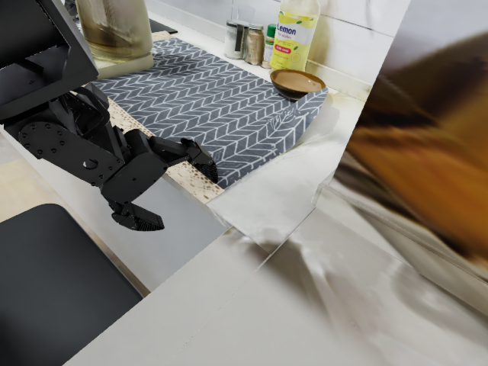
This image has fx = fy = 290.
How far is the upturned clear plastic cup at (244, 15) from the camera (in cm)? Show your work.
Physical size ≈ 6.7 cm
Endpoints: (229, 13), (253, 17)
Apparent size = √((253 - 229)² + (17 - 13)²) = 24 px
Distance from the camera = focal length · physical size / apparent size = 290 · 6.7 / 24 = 81.0 cm
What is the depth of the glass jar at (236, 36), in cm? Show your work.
Physical size ≈ 9.4 cm
Endpoints: (233, 58), (238, 23)
Apparent size = √((238 - 233)² + (58 - 23)²) = 35 px
Distance from the camera = focal length · physical size / apparent size = 290 · 9.4 / 35 = 77.9 cm
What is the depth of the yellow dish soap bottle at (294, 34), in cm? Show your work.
Physical size ≈ 9.5 cm
Endpoints: (275, 31), (312, 38)
Apparent size = √((312 - 275)² + (38 - 31)²) = 38 px
Distance from the camera = focal length · physical size / apparent size = 290 · 9.5 / 38 = 72.5 cm
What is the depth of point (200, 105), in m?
0.630
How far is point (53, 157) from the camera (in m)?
0.272
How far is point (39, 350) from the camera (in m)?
0.679
